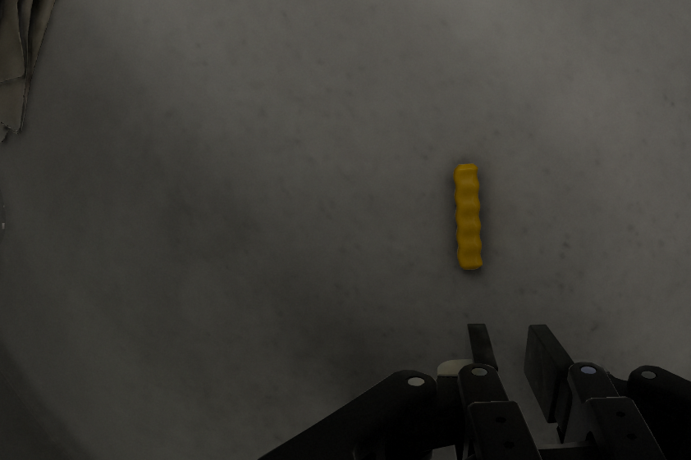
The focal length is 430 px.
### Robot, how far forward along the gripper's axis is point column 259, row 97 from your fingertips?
58mm

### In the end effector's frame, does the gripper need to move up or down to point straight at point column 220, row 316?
down

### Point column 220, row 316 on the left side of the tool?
yes

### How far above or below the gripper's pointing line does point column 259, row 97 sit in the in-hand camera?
up by 105mm

